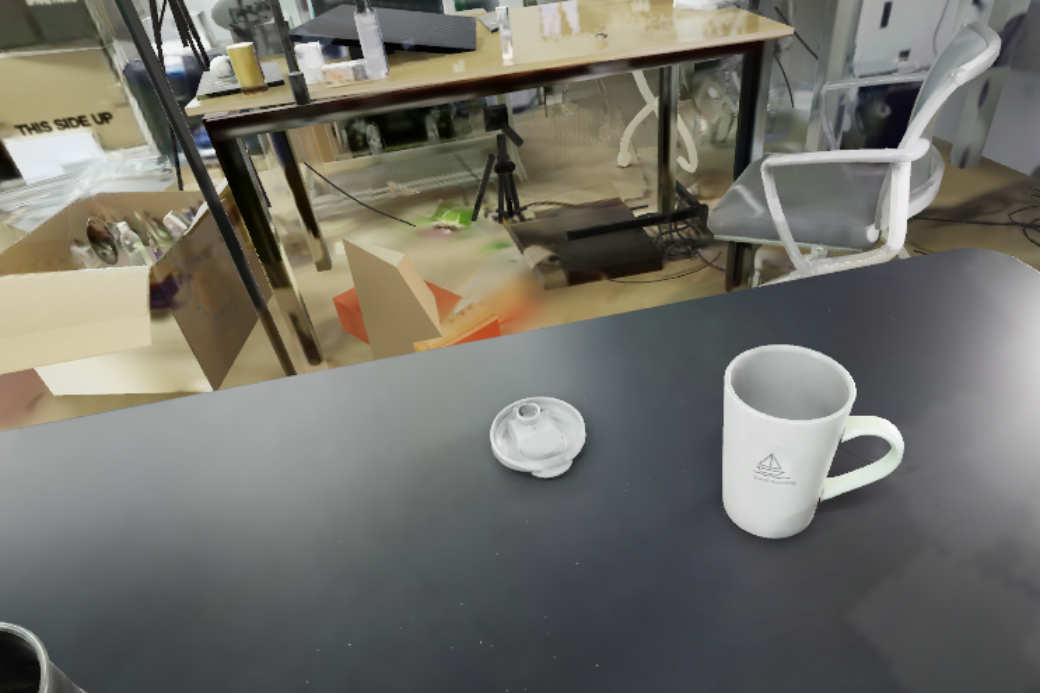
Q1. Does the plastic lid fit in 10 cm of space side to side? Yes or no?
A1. yes

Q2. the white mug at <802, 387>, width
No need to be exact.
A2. 12 cm

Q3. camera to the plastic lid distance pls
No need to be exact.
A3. 60 cm

